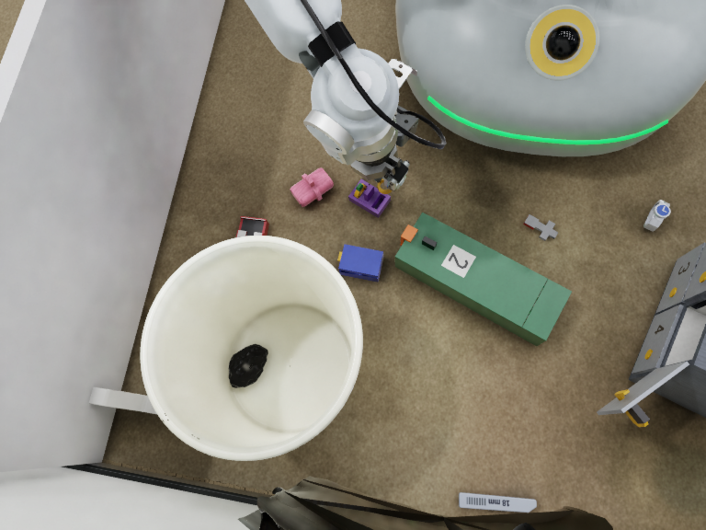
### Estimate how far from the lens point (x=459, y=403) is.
841 millimeters

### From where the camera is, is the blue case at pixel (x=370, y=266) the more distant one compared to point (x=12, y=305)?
Yep

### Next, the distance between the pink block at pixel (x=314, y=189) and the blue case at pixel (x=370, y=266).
169 millimeters

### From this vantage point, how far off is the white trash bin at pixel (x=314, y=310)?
897 millimeters

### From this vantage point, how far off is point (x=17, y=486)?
628 millimeters

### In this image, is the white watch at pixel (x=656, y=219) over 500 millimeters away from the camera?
Yep

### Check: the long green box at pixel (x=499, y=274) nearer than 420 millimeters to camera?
Nope

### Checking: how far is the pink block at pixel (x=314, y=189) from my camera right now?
929 millimeters

